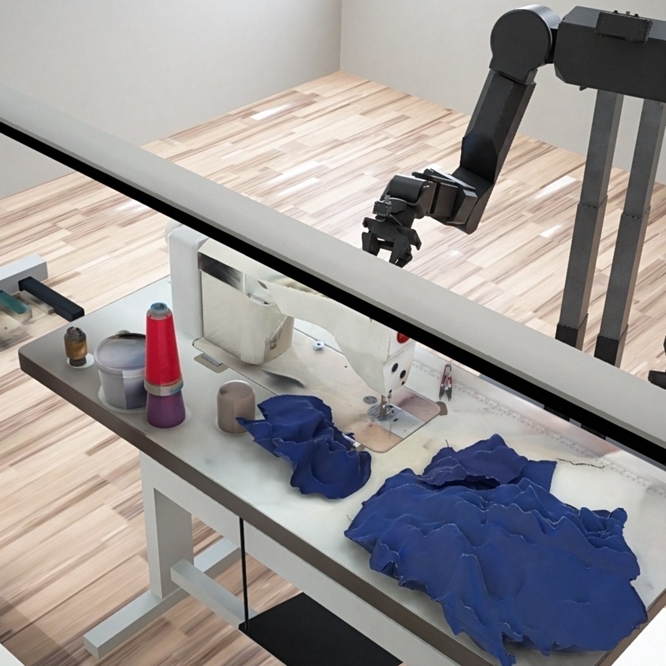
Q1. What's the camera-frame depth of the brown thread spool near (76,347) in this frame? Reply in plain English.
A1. It's about 2.11m away.

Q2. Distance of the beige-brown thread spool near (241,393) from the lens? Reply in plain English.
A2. 1.96m, roughly.

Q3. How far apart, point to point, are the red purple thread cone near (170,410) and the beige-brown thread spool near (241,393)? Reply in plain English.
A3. Straight line: 0.13m.

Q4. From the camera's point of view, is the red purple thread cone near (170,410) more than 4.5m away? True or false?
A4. false

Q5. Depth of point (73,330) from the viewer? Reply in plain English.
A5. Its depth is about 2.12m.

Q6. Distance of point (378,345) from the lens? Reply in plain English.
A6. It's about 1.91m away.

